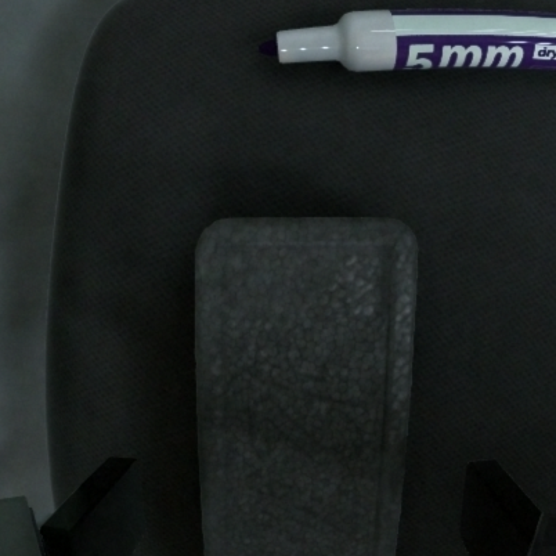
A straight line from the point at x=100, y=202 to the gray eraser block at x=298, y=490 would be 94 millimetres long.
As for the gray eraser block at x=298, y=490 and the point at x=85, y=358, the farther away is the point at x=85, y=358.
From where the picture was taken, the point at x=511, y=455 is about 136 millimetres away.
